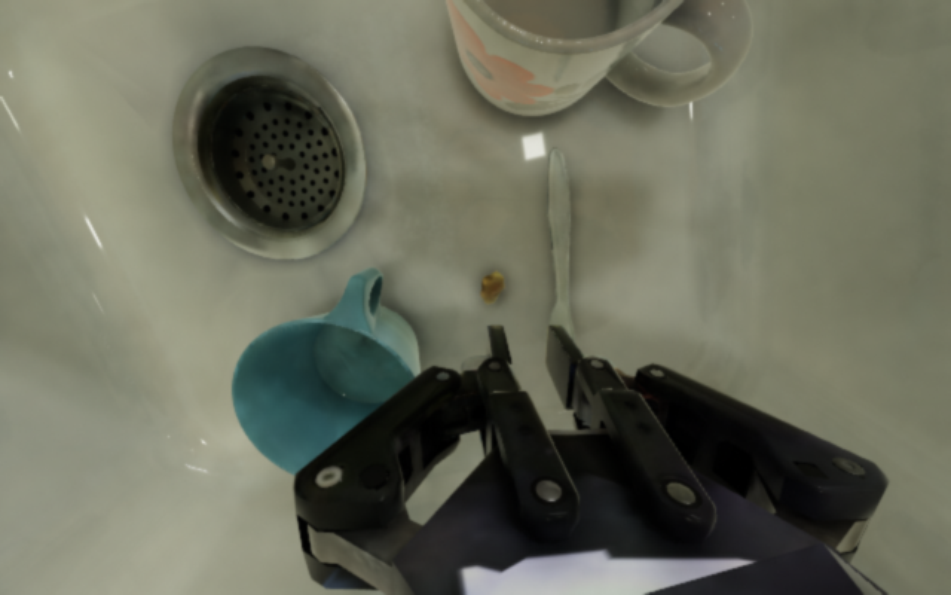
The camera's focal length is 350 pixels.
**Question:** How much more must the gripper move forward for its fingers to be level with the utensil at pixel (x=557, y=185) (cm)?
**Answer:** 5.5 cm

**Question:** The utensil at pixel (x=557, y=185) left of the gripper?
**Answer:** no

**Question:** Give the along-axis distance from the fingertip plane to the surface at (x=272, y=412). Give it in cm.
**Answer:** 1.6 cm

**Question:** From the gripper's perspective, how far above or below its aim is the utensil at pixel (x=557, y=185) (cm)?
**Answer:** 7.3 cm up

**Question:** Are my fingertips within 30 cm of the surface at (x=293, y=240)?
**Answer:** yes

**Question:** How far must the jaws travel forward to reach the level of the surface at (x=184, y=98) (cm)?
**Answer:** 7.7 cm

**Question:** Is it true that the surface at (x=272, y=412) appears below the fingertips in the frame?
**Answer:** yes

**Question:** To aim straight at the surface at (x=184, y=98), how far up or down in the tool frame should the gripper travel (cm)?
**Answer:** 12.0 cm up

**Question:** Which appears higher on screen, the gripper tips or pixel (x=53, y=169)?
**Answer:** pixel (x=53, y=169)

